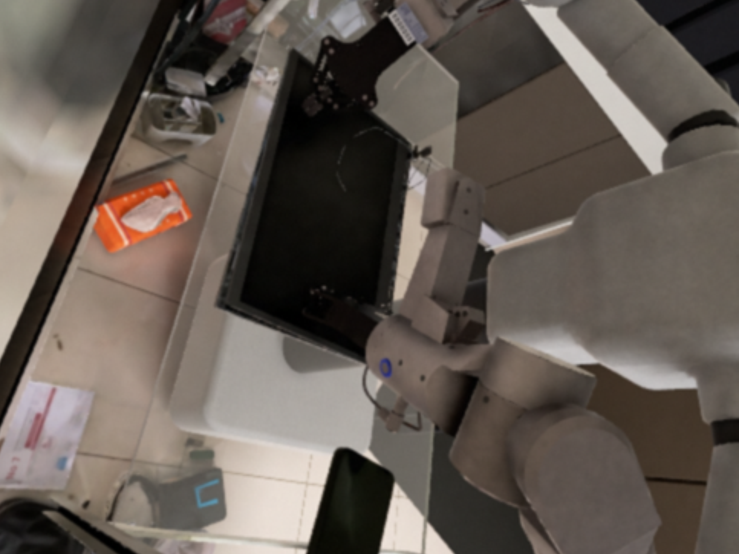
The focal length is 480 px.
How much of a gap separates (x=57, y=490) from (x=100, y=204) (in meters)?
0.65

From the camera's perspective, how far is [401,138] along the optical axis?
26.55 inches

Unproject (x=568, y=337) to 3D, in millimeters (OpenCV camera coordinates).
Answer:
(273, 83, 673)

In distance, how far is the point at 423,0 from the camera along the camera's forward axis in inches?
15.23

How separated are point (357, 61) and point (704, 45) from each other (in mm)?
1313

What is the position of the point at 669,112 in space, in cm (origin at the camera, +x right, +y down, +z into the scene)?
(42.2, -23.2, 68.7)

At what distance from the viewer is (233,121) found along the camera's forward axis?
1554 millimetres

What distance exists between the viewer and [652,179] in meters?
0.64

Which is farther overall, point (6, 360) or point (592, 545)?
point (6, 360)

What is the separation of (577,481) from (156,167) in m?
1.35

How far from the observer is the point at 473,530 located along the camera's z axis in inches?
76.42

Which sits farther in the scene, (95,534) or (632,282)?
(632,282)

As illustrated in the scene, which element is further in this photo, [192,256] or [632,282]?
[192,256]

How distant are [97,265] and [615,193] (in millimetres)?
1141

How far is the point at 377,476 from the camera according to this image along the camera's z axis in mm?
503

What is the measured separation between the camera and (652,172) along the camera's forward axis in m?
1.79

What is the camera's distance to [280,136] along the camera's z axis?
523 millimetres
